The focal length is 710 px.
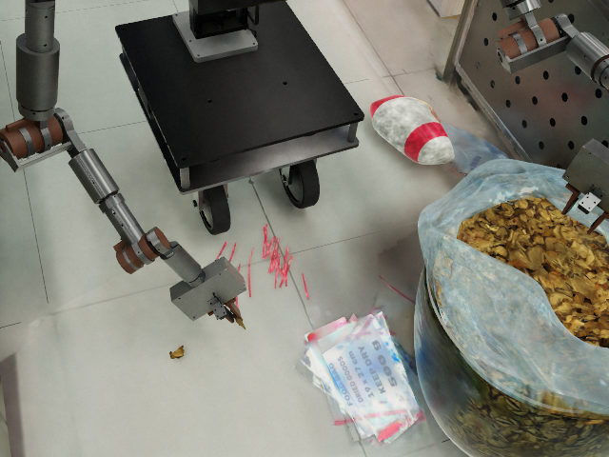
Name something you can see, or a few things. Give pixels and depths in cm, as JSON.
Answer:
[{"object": "plastic food bag", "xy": [382, 400], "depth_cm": 166.5}, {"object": "clear plastic bags", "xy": [340, 322], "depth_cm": 179.2}]

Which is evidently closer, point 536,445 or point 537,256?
point 536,445

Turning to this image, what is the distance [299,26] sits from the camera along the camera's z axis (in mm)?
1895

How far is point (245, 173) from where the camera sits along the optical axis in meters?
1.681

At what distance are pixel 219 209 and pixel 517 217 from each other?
71.6 centimetres

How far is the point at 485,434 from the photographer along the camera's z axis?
1.413 metres

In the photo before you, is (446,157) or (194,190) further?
(446,157)

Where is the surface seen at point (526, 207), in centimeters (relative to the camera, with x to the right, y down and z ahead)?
(49.3, -4.7, 157.8)

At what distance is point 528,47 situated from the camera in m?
1.402

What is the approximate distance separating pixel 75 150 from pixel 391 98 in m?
1.042

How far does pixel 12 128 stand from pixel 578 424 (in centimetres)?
118.5

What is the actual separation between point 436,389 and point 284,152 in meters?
0.663

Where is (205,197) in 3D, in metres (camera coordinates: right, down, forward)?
(-0.256, -0.080, 1.829)

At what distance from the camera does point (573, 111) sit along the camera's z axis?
182.9cm

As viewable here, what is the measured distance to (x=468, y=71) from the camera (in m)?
2.247

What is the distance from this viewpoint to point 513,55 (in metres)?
1.408

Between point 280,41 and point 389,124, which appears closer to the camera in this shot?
point 280,41

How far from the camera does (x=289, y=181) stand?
1.915m
